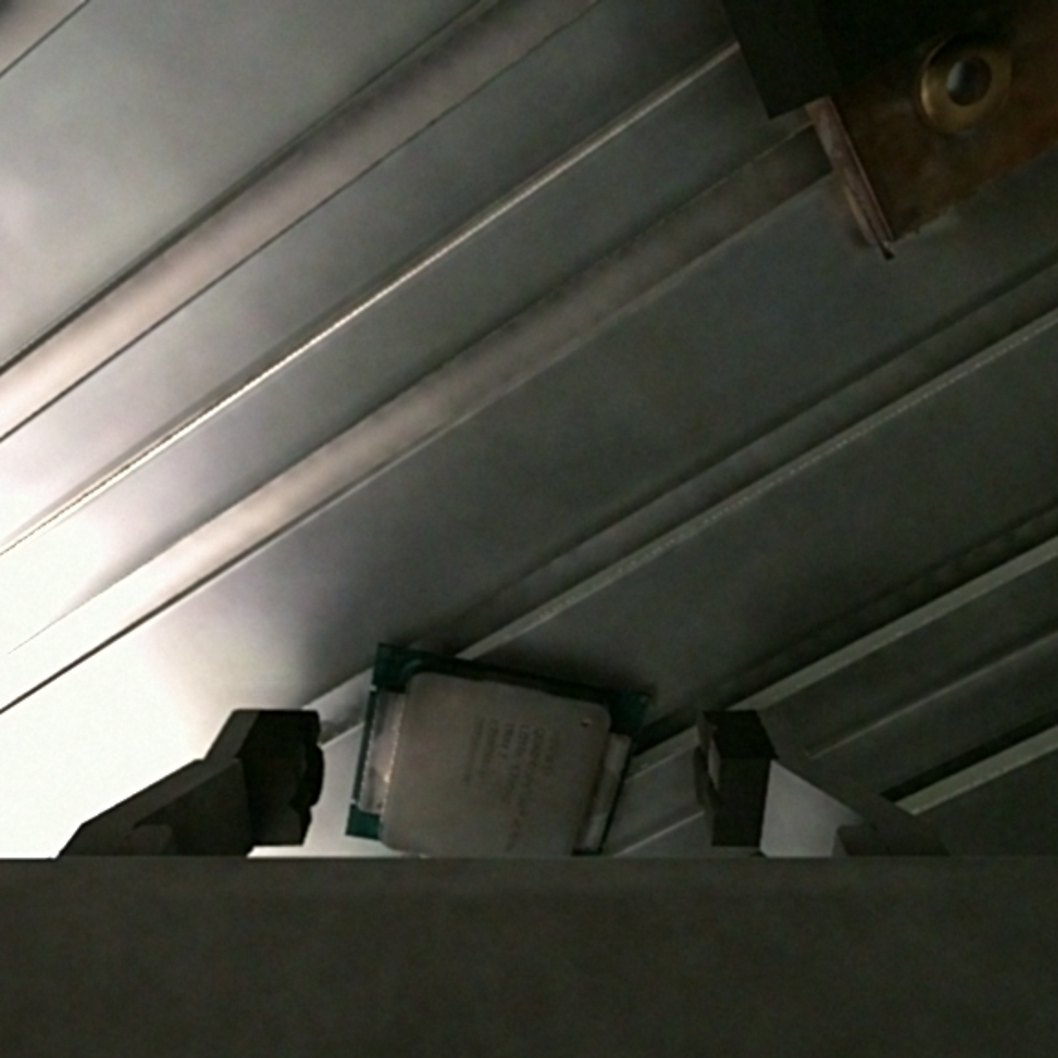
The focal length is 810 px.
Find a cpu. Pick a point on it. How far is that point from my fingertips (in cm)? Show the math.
Where the fingertips would meet: pixel (508, 737), depth ≈ 15.1 cm
Cpu: pixel (546, 739), depth ≈ 15.4 cm
Forward = object depth - fingertip depth = 15.4 - 15.1 = 0.3 cm
Right of the fingertips ≈ 0.7 cm
Down from the fingertips ≈ 0.1 cm
Total distance = √(forward² + right² + down²) = √(0.3² + 0.7² + 0.1²) = 0.8 cm
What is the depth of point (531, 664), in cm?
15.4
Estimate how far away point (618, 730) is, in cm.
15.7
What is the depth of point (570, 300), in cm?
13.9
